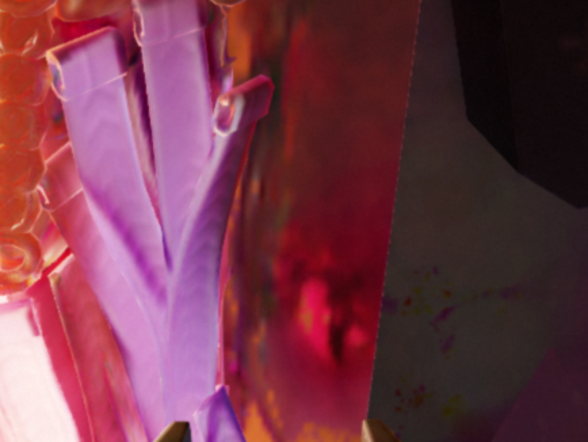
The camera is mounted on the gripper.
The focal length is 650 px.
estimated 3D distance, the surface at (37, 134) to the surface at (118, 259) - 5 cm
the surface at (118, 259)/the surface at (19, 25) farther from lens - the surface at (118, 259)
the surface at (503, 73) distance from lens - 69 cm
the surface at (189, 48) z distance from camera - 19 cm
